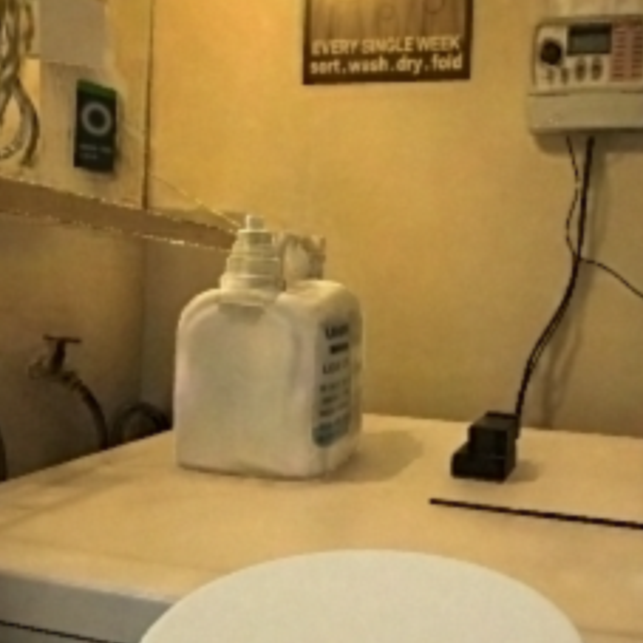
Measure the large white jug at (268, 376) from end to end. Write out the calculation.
Actual size ≈ 26.2 cm
Edges: (264, 478), (275, 229)
Size in pixels = √((275 - 264)² + (478 - 229)²) = 249 px
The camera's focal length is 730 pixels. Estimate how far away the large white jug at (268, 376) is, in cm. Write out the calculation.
Distance = focal length · actual size / size in pixels = 730 · 26.2 / 249 = 76.8 cm
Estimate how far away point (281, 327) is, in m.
0.71
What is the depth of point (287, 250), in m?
0.82
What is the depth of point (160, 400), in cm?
131.9
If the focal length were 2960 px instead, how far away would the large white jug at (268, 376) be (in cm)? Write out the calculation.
Distance = focal length · actual size / size in pixels = 2960 · 26.2 / 249 = 311.5 cm
